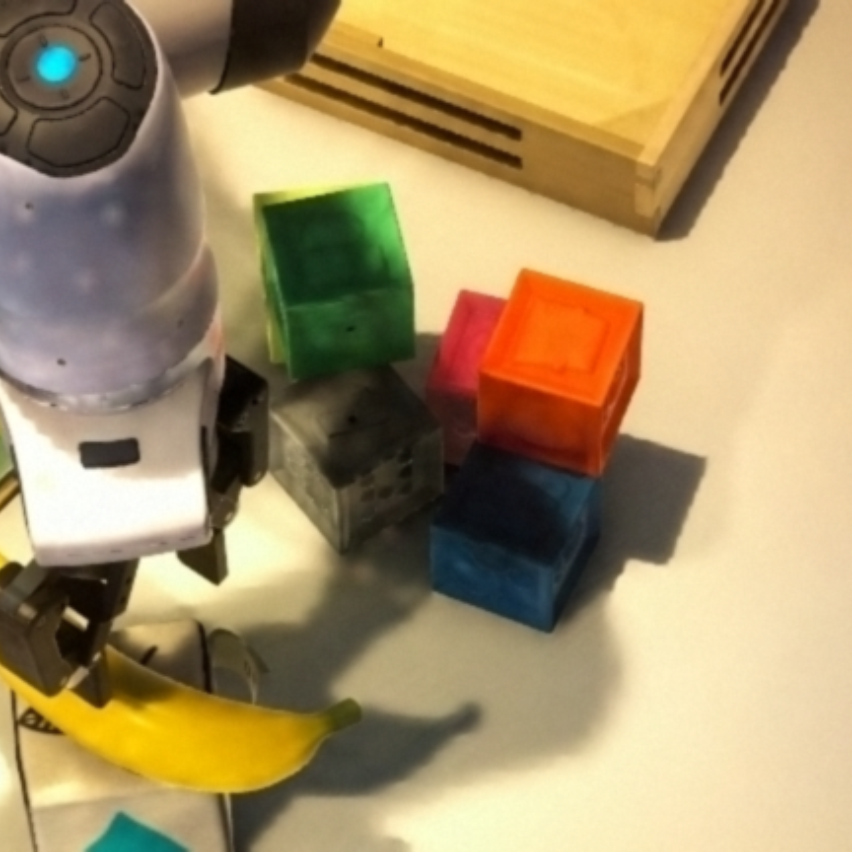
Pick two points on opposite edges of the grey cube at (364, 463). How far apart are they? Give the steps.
Real size ≈ 7.3 cm
Opposite edges: (310, 377), (400, 519)
Size in pixels = sqrt((400 - 310)^2 + (519 - 377)^2) = 168 px
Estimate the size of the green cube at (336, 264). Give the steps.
Real size ≈ 7.4 cm
Opposite edges: (323, 195), (357, 368)
Size in pixels = sqrt((357 - 323)^2 + (368 - 195)^2) = 176 px
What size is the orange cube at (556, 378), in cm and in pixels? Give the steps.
Real size ≈ 7.5 cm
Opposite edges: (533, 459), (584, 286)
Size in pixels = sqrt((584 - 533)^2 + (459 - 286)^2) = 180 px
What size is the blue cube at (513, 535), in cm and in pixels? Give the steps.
Real size ≈ 6.8 cm
Opposite edges: (485, 610), (541, 461)
Size in pixels = sqrt((541 - 485)^2 + (610 - 461)^2) = 159 px
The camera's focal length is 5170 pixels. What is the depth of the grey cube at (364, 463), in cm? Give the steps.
Depth = focal length * real size / size in pixels = 5170 * 7.3 / 168 = 224.6 cm
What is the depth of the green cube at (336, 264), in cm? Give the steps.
Depth = focal length * real size / size in pixels = 5170 * 7.4 / 176 = 217.4 cm
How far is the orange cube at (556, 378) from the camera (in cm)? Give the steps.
Depth = focal length * real size / size in pixels = 5170 * 7.5 / 180 = 215.4 cm
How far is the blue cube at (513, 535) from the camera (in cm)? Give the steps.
Depth = focal length * real size / size in pixels = 5170 * 6.8 / 159 = 221.1 cm
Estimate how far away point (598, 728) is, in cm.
211.1
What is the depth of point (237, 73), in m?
1.813
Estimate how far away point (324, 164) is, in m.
2.278
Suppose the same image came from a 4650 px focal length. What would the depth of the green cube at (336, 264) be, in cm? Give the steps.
Depth = focal length * real size / size in pixels = 4650 * 7.4 / 176 = 195.5 cm
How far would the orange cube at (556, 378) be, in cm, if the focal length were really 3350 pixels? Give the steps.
Depth = focal length * real size / size in pixels = 3350 * 7.5 / 180 = 139.6 cm
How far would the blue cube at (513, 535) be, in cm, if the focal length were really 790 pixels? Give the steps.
Depth = focal length * real size / size in pixels = 790 * 6.8 / 159 = 33.8 cm
